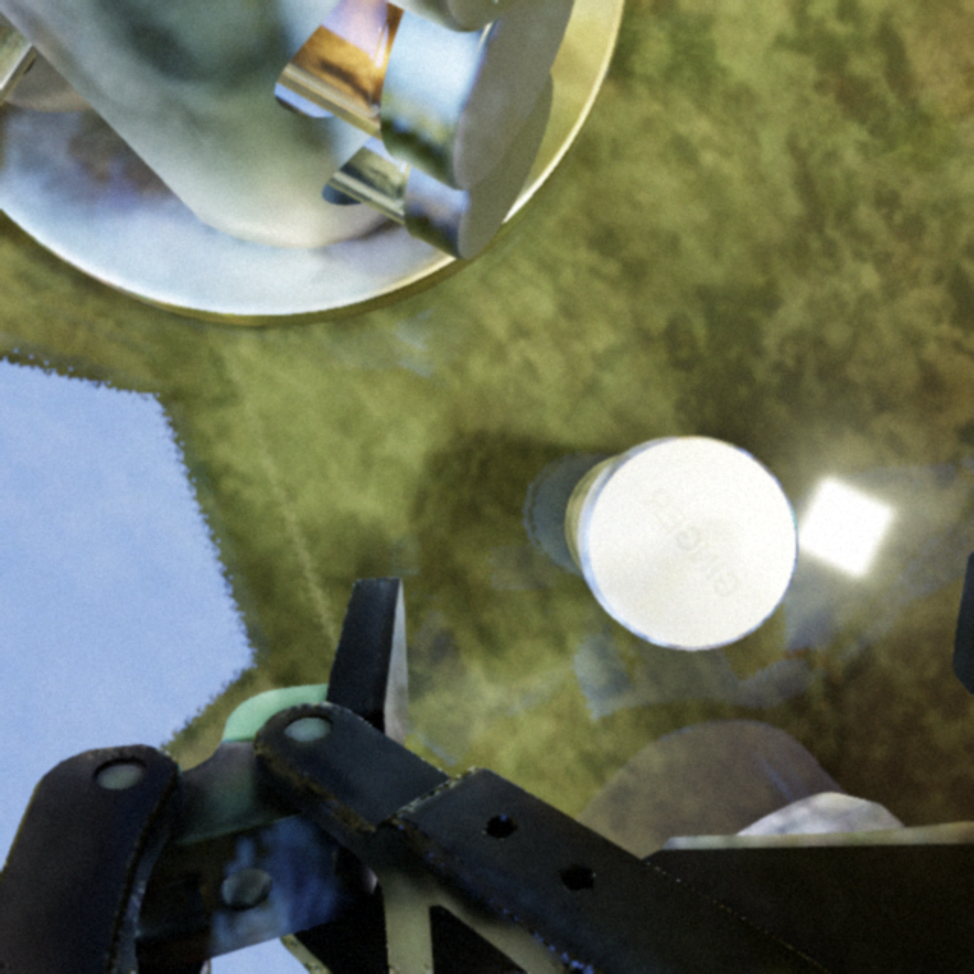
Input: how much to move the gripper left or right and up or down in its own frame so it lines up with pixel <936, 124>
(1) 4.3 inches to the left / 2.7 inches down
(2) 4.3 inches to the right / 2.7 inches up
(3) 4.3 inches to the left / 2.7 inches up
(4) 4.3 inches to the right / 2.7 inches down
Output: (2)
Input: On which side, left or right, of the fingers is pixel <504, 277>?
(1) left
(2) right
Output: (1)
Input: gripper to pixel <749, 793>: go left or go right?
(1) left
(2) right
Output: (2)
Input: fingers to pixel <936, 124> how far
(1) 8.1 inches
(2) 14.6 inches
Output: (1)
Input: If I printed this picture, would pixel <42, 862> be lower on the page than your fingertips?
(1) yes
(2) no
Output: (1)
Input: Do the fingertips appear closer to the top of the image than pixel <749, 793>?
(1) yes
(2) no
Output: (1)
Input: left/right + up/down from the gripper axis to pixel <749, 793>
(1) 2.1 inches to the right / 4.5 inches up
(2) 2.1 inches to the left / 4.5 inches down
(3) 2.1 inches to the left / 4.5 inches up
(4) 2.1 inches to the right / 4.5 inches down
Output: (4)
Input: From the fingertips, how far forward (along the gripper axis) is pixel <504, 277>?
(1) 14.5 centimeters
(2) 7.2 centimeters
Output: (1)
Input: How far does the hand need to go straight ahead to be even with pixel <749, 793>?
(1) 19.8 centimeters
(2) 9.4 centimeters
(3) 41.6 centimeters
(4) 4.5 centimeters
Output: (2)
